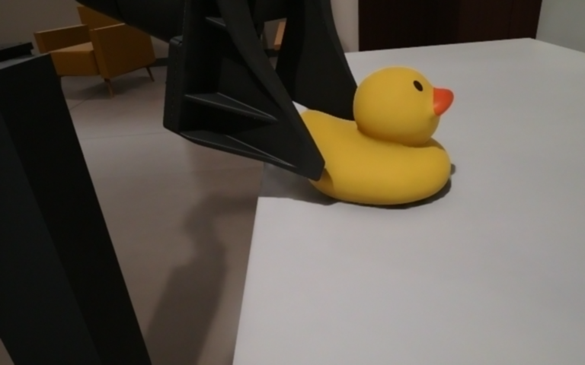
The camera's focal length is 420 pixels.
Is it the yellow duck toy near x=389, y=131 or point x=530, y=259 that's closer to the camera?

point x=530, y=259

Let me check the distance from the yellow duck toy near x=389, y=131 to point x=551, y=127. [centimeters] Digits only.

17.7

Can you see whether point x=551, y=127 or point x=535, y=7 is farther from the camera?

point x=535, y=7

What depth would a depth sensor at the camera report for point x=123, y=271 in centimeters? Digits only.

146.2

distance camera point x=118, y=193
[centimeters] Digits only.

202.5

